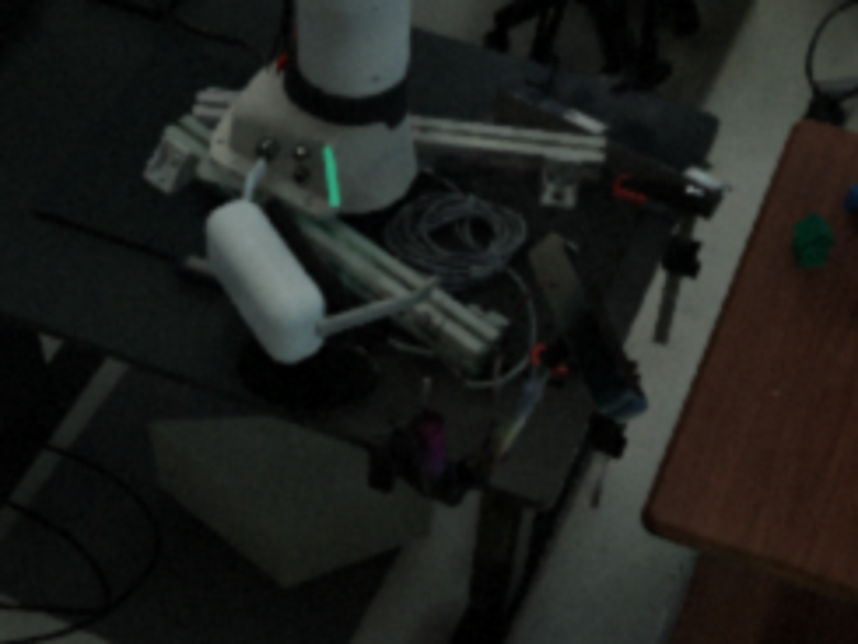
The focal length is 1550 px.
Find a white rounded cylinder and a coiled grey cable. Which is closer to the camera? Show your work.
White rounded cylinder: pixel (274, 246), depth ≈ 145.4 cm
Coiled grey cable: pixel (450, 264), depth ≈ 161.8 cm
Compare the depths: 145.4 < 161.8
Closer: white rounded cylinder
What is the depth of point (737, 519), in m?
1.429
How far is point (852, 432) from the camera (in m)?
1.488
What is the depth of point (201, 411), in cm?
243.6
